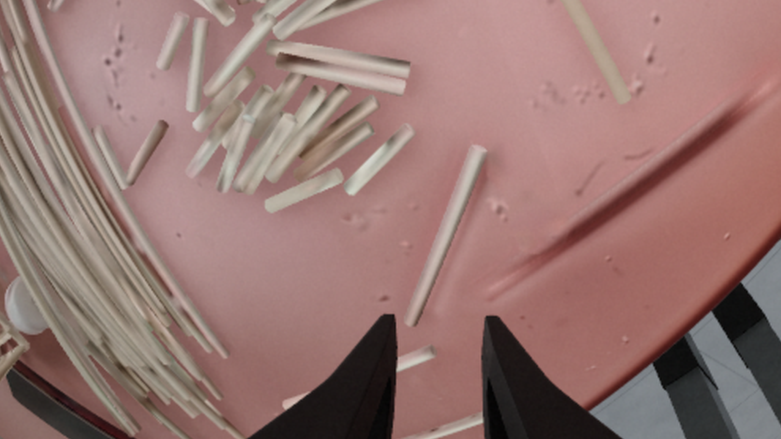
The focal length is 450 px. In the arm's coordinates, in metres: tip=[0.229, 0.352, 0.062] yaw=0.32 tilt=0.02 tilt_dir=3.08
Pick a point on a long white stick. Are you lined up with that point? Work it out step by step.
Long white stick: pixel (477, 155)
Where the gripper would land: (443, 231)
Error right in the image ≈ 0.010 m
Error up in the image ≈ 0.026 m
Image right, in the arm's axes = (cos(yaw), sin(yaw)) = (cos(0.32), sin(0.32)) = (0.949, 0.315)
Image up, in the arm's axes = (-sin(yaw), cos(yaw)) = (-0.315, 0.949)
Move = error right × image right + error up × image up = 0.010 × (0.949, 0.315) + 0.026 × (-0.315, 0.949) = (0.001, 0.028) m
New position = tip + move = (0.229, 0.352) + (0.001, 0.028) = (0.230, 0.380) m
Length of the move = √(0.001² + 0.028²) = 0.028 m
Lined up (within 0.02 m)? 0.028 ≥ 0.02, so no
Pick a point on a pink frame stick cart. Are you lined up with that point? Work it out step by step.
Pink frame stick cart: pixel (18, 294)
Where the gripper would land: (443, 231)
Error right in the image ≈ -0.213 m
Error up in the image ≈ -0.041 m
Image right, in the arm's axes = (cos(yaw), sin(yaw)) = (cos(0.32), sin(0.32)) = (0.949, 0.315)
Image up, in the arm's axes = (-sin(yaw), cos(yaw)) = (-0.315, 0.949)
Move = error right × image right + error up × image up = -0.213 × (0.949, 0.315) + (-0.041) × (-0.315, 0.949) = (-0.189, -0.106) m
New position = tip + move = (0.229, 0.352) + (-0.189, -0.106) = (0.040, 0.246) m
Length of the move = √((-0.189)² + (-0.106)²) = 0.217 m
Lined up (within 0.02 m)? 0.217 ≥ 0.02, so no
